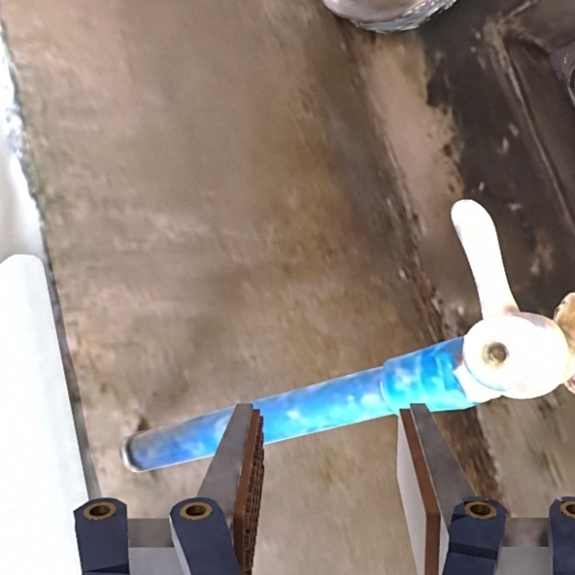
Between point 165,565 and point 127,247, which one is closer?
point 165,565

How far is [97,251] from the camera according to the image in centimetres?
46.3

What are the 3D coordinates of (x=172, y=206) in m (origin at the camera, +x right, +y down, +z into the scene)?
(-0.076, -0.054, 0.521)

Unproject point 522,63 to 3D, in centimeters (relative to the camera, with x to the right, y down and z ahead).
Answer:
(21.0, -20.0, 68.6)

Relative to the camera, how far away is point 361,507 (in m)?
0.541

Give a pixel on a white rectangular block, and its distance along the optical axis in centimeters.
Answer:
[36,412], 40.3 centimeters

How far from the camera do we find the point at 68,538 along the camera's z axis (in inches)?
15.28

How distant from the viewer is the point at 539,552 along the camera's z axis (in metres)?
0.147

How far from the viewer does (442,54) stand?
714mm

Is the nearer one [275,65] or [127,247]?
[127,247]

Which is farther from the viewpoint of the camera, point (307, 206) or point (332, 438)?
point (307, 206)

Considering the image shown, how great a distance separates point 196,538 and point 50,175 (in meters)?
0.356

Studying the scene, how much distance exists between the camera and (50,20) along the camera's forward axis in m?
0.505

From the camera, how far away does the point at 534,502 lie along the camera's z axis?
65.4 centimetres

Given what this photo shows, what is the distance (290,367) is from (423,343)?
176 mm

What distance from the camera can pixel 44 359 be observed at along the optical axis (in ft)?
1.354

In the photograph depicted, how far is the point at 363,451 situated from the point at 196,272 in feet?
0.584

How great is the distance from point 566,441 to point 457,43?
36.2 cm
